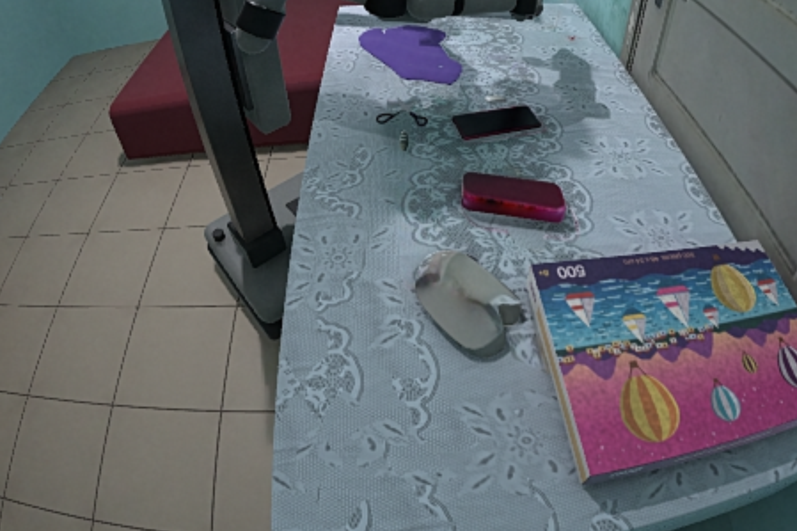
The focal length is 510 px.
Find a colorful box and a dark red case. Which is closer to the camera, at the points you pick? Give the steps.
Colorful box: at (671, 366), depth ~ 58.8 cm
Dark red case: at (503, 194), depth ~ 81.8 cm
Compare the depths: 58.8 < 81.8
Answer: colorful box
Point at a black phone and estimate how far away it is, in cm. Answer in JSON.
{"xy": [473, 126], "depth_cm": 99.6}
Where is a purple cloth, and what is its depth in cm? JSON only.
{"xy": [430, 61], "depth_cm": 118.9}
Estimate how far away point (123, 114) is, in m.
1.818
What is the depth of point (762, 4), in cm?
70.5
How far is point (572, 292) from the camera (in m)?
0.668
